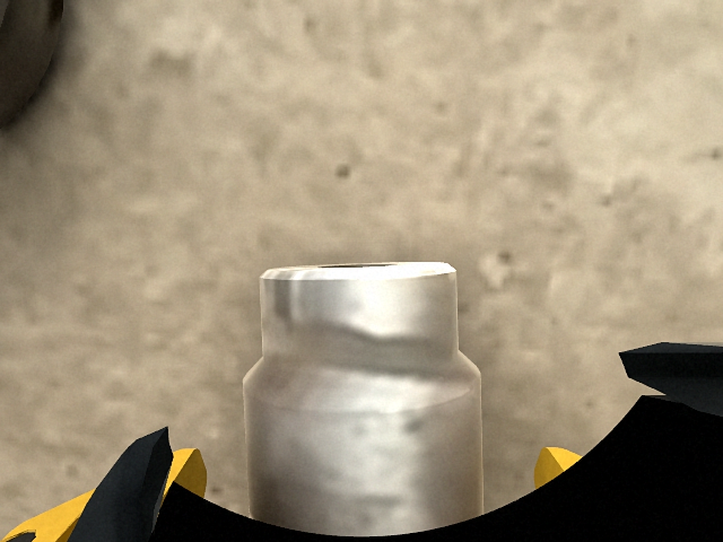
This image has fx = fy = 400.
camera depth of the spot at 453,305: 102 mm
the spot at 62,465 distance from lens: 149 mm
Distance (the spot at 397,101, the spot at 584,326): 102 mm
